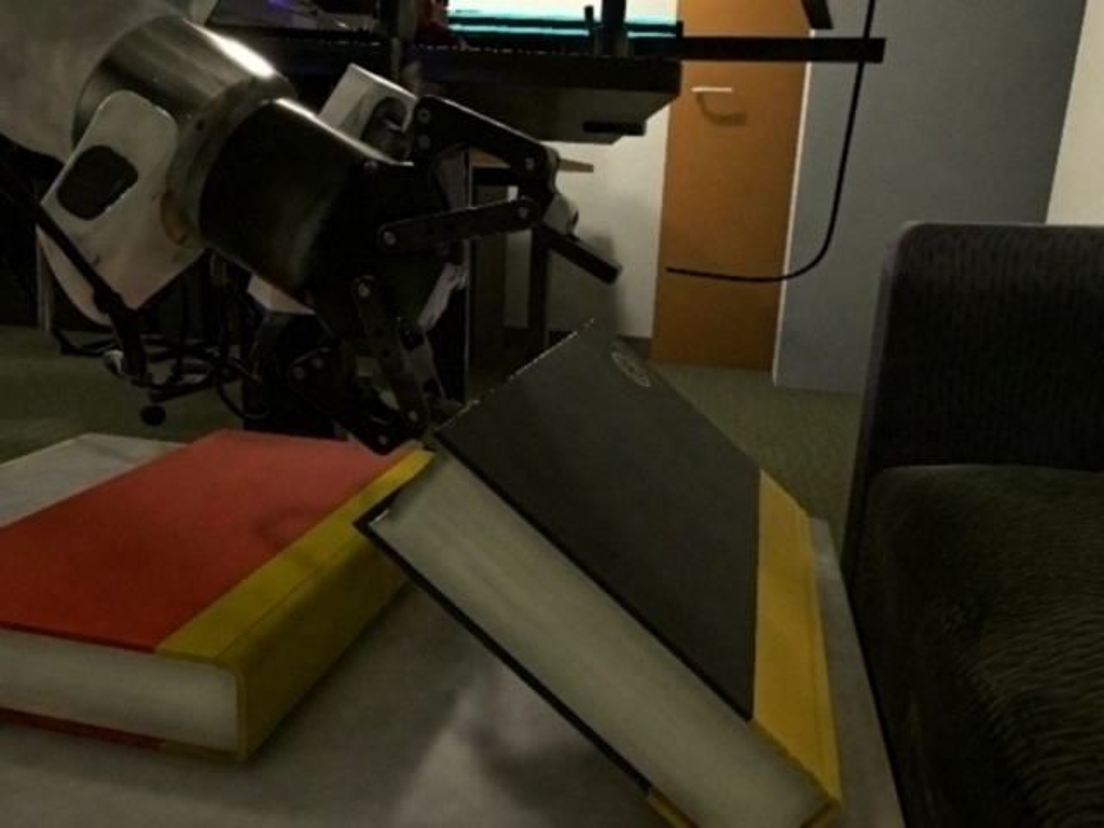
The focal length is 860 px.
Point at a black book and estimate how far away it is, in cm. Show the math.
Location: (656, 656)
Endpoints: (464, 410), (836, 758)
Size in the image = √((836 - 464)² + (758 - 410)²) = 509 px
Real size ≈ 15.8 cm
Depth = focal length × real size / size in the image = 860 × 15.8 / 509 = 26.7 cm
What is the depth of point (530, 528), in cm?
25.2
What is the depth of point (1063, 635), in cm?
47.5
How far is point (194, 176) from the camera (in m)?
0.35
